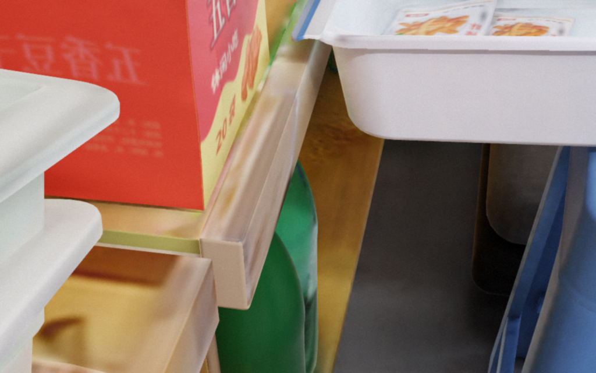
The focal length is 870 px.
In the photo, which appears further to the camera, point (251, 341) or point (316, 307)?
point (316, 307)

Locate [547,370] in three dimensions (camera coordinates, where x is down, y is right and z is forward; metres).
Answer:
(0.113, 0.154, 0.536)

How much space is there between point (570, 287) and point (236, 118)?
8.51 inches

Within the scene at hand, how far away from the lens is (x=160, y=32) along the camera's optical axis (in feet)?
1.223

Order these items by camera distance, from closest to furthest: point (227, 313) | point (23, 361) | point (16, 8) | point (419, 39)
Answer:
1. point (23, 361)
2. point (16, 8)
3. point (419, 39)
4. point (227, 313)

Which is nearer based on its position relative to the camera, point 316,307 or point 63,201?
point 63,201

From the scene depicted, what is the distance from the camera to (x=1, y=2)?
1.244 feet

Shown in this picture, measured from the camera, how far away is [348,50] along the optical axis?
1.665ft

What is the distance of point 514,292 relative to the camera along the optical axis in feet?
2.763

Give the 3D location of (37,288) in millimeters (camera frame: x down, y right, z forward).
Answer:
(31, -79, 265)

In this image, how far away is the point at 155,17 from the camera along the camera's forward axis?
369 millimetres

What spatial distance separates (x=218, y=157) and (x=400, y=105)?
13.0 centimetres

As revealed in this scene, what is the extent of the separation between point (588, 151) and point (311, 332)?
16.07 inches

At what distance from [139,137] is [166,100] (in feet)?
0.091

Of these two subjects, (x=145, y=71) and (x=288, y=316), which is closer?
(x=145, y=71)

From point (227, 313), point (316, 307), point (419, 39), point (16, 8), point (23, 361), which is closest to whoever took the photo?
point (23, 361)

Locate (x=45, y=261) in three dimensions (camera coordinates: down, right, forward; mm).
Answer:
(24, -82, 281)

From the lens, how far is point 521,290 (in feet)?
2.724

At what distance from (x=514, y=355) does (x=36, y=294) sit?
0.642 m

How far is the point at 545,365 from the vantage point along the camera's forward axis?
21.13 inches

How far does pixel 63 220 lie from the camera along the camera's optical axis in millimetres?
316

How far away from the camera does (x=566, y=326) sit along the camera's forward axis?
513 mm

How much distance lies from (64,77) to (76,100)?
0.117 m
